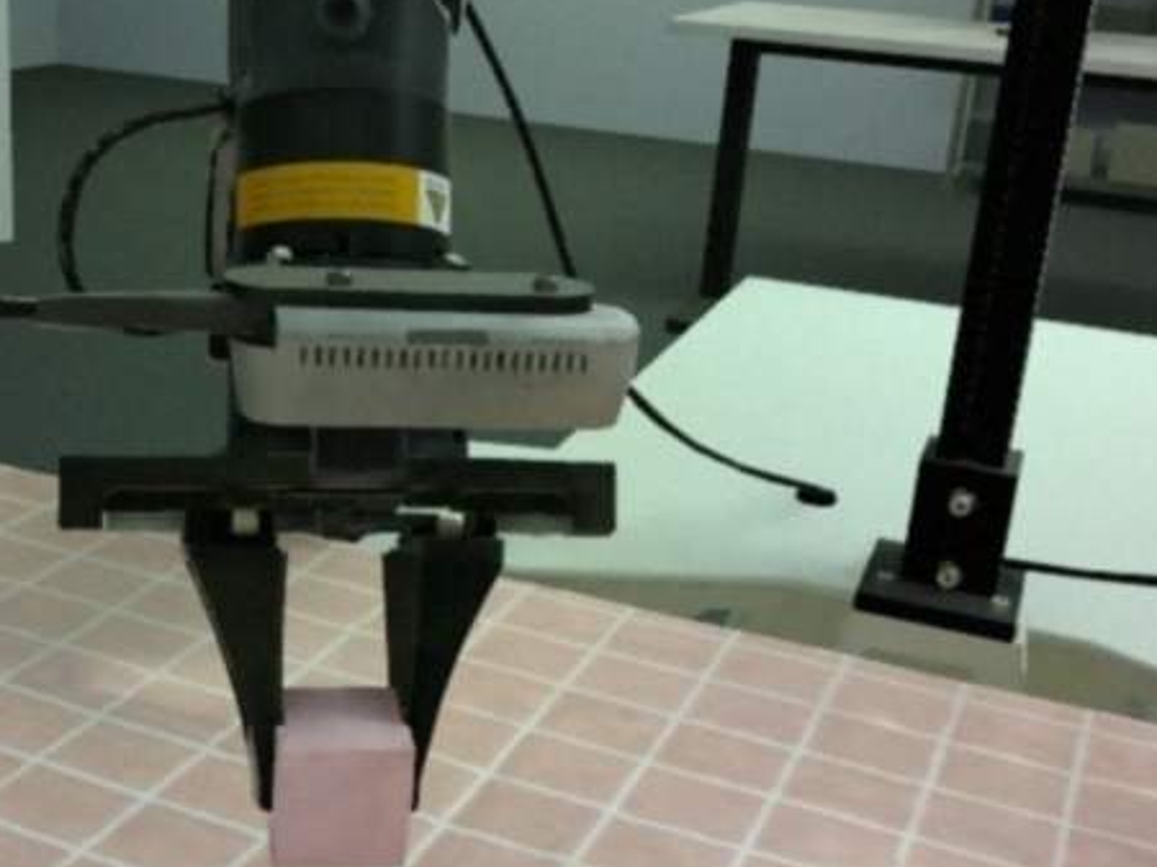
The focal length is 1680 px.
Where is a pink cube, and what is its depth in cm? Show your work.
Position in the image: (345, 803)
Edge pixels: (275, 778), (413, 778)
Size in the image = 413 - 275 = 138 px
True size: about 3.4 cm
Depth = focal length * true size / size in the image = 1680 * 3.4 / 138 = 41.4 cm
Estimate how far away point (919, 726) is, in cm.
65.6
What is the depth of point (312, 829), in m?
0.41
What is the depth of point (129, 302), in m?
0.35
